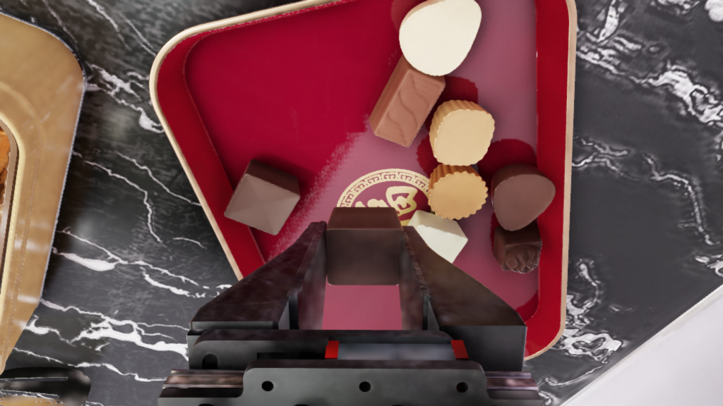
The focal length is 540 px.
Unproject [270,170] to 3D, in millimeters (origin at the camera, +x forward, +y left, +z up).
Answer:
(255, 43, 15)

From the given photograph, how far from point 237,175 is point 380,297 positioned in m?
0.114

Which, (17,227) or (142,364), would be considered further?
(142,364)

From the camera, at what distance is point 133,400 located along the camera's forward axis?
0.374 m

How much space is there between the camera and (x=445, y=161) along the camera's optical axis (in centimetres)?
24.2

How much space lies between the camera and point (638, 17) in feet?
0.756

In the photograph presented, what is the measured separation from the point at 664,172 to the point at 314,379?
24.3 cm

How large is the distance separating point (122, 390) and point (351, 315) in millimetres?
170

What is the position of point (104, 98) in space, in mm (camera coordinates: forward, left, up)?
(238, 112, 46)

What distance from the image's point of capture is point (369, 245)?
0.643ft

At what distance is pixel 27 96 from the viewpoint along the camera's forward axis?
0.624ft

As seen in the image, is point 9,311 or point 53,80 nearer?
point 53,80

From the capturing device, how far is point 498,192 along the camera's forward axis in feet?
0.845

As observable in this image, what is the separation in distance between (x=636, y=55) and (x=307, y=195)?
164mm

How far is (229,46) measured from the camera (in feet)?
0.733

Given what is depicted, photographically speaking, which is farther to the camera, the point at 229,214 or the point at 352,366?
the point at 229,214

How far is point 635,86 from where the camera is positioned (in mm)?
250
